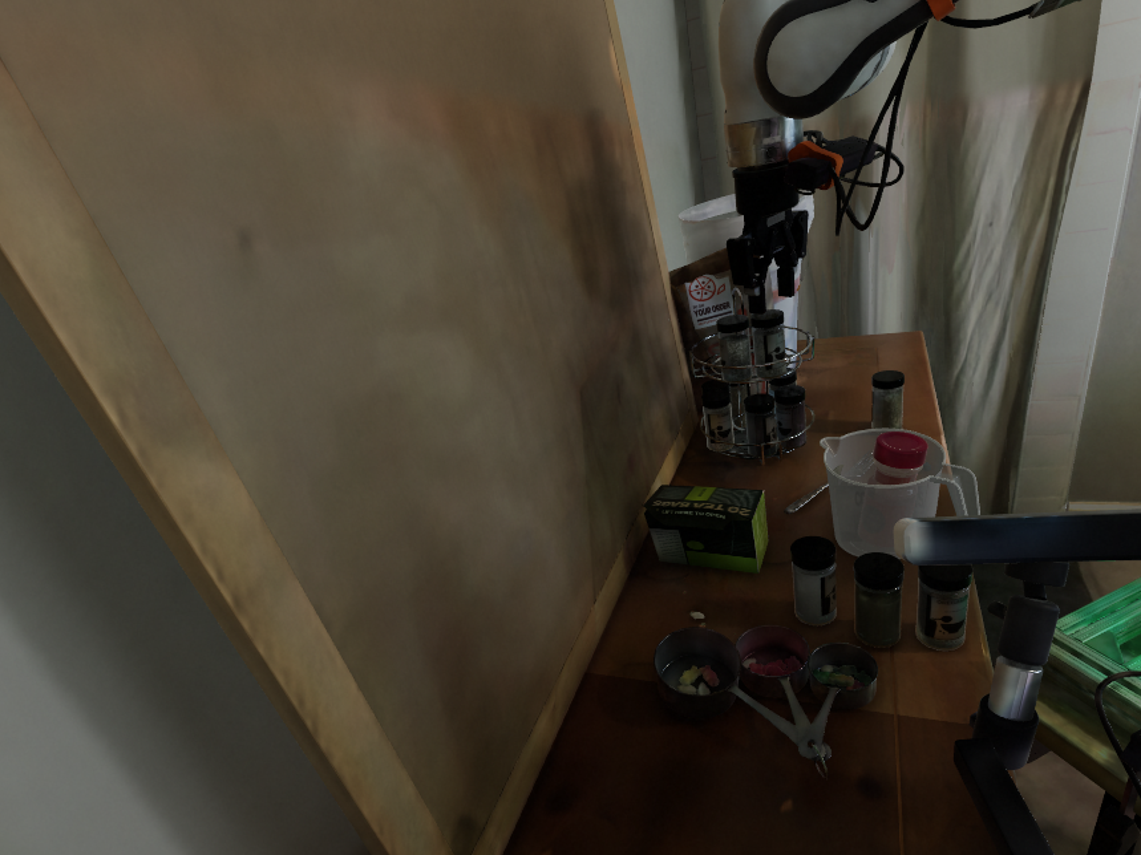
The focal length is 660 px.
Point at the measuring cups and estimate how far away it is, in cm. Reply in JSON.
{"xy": [702, 645], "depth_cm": 69.2}
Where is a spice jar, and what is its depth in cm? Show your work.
Pixel: (812, 566)
Edges: (813, 536), (813, 625)
Size in pixels = 625 - 536 = 89 px
Real size ≈ 9.8 cm
Distance from the camera = focal length · real size / size in pixels = 660 · 9.8 / 89 = 72.7 cm
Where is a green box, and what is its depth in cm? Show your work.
Pixel: (695, 517)
Edges: (648, 525), (767, 531)
Size in pixels = √((767 - 648)² + (531 - 525)²) = 119 px
Real size ≈ 15.0 cm
Distance from the camera = focal length · real size / size in pixels = 660 · 15.0 / 119 = 83.2 cm
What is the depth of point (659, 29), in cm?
149.9
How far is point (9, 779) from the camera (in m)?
0.360
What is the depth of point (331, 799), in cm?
57.8
